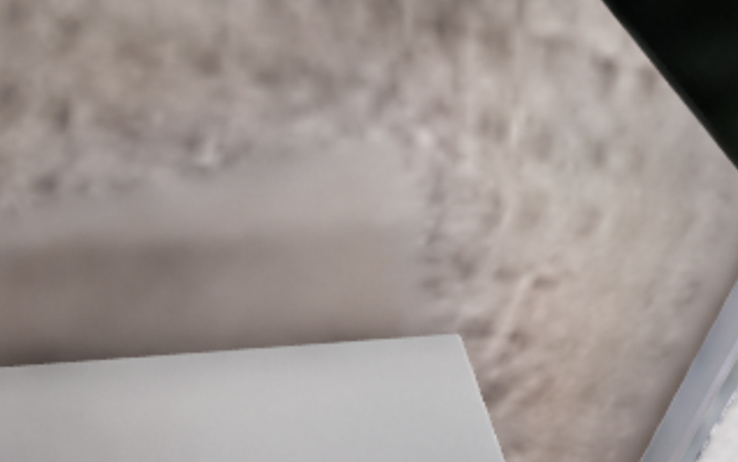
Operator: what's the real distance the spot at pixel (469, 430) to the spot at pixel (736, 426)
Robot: Around 46 millimetres
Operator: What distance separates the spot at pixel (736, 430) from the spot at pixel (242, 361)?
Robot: Around 76 millimetres
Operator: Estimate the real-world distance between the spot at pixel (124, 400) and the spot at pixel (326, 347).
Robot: Around 32 millimetres
